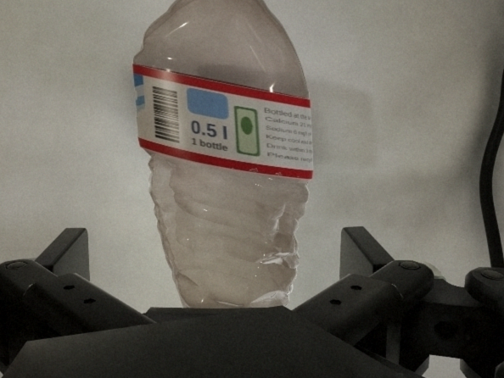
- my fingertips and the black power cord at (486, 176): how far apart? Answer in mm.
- 158 millimeters
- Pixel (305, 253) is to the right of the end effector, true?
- yes
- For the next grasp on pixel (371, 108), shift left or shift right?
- right
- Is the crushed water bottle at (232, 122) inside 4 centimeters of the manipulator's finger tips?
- no
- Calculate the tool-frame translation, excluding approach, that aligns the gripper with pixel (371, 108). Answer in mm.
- right by 81 millimeters; up by 41 millimeters
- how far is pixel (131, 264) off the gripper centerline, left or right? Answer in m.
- left by 0.045 meters
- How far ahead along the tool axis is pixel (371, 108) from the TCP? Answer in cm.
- 8.9 centimeters
